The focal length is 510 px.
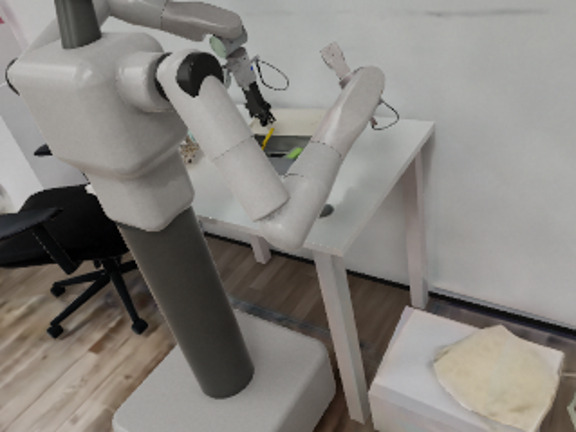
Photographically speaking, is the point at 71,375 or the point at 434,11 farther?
the point at 71,375

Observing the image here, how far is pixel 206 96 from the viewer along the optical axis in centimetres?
82.3

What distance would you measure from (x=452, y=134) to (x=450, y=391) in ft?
2.38

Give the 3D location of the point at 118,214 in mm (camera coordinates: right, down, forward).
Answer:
(-362, -3, 1097)

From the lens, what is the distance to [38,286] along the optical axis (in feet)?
8.20

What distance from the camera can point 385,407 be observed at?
4.696ft

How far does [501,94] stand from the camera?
1.33m

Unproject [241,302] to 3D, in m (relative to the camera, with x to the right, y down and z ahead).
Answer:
(-0.194, 0.363, 2.117)

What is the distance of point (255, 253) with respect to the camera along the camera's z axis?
228.0 cm

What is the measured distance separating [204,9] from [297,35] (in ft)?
1.34

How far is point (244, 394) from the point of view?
1.43 m

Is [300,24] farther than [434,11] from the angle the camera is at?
Yes

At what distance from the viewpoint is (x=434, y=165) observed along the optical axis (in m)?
1.57

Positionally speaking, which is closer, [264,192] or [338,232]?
[264,192]

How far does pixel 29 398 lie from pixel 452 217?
5.543 ft

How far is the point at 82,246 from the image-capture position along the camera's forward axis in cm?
190.6

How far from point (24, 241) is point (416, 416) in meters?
1.59
